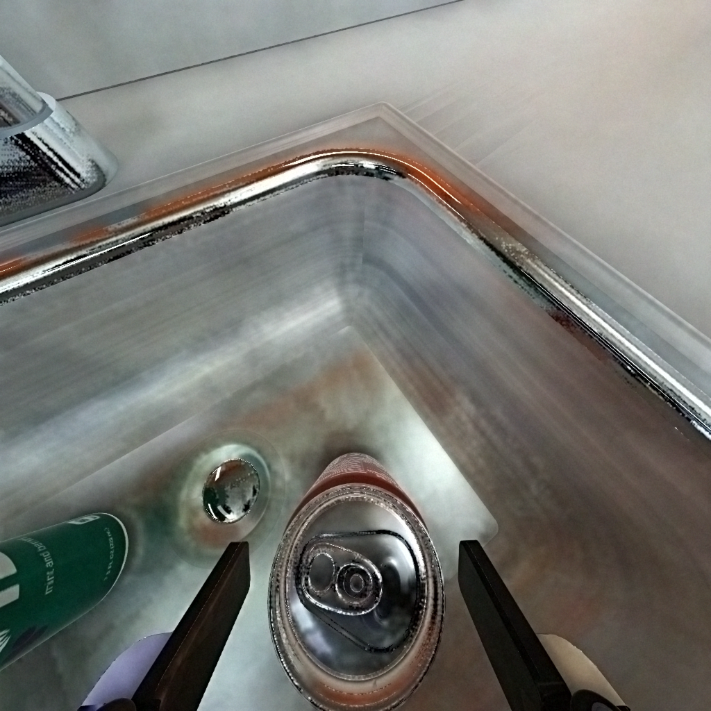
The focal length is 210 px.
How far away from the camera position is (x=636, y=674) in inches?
3.82

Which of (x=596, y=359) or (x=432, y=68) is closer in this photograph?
(x=596, y=359)

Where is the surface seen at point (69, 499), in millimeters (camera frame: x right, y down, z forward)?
(-216, 109, 157)

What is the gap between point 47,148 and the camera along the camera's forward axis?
0.095m

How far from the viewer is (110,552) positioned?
0.442ft

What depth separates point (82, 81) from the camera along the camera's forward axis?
0.142m

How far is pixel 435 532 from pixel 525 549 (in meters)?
0.062

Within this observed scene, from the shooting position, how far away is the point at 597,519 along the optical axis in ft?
0.416

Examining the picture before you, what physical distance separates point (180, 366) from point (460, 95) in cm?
29.6

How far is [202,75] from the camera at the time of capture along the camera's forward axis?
0.514 ft

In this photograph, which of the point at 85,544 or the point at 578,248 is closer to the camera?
the point at 578,248

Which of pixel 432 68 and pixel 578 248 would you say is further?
pixel 432 68

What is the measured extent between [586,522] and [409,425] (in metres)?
0.120

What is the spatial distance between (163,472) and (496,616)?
221 millimetres

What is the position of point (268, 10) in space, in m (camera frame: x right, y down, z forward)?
(-0.067, -0.266, 0.160)

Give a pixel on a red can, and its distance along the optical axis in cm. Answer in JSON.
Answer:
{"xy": [361, 619], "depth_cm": 6.2}

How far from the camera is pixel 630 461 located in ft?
0.317

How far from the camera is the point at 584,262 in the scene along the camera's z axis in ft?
0.306
